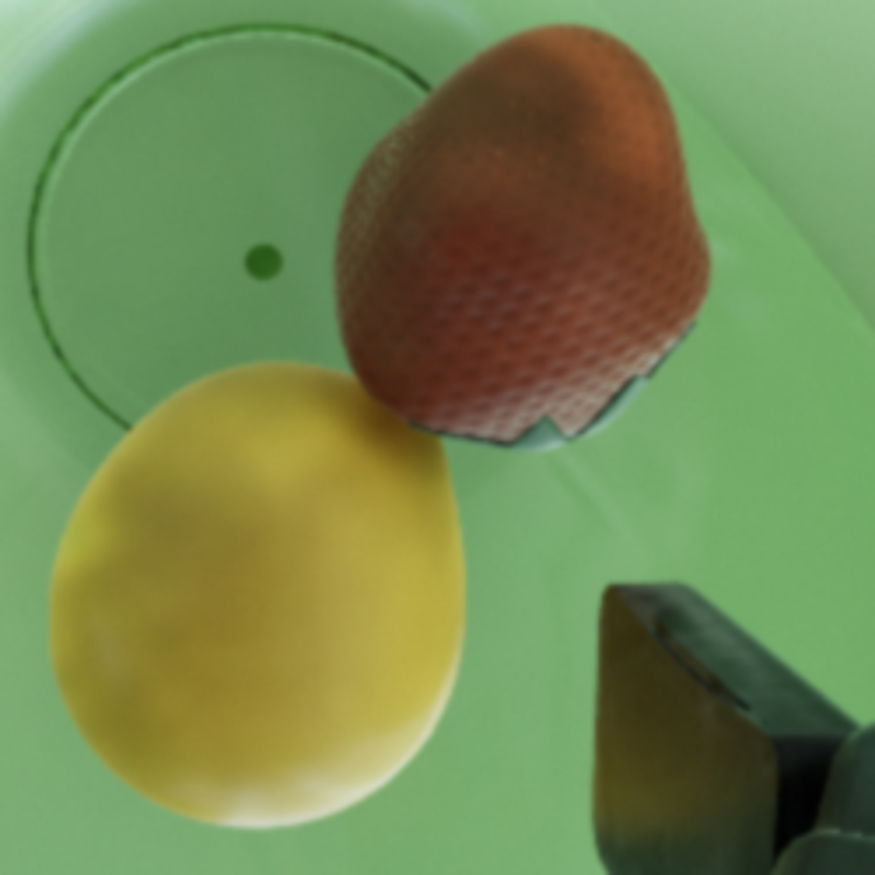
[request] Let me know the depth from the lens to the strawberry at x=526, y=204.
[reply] 16 centimeters.
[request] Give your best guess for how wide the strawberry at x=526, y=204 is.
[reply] 5 centimeters.
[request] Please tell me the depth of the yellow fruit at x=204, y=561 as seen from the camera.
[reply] 18 centimeters.
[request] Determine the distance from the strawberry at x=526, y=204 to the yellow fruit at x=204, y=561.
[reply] 5 centimeters.
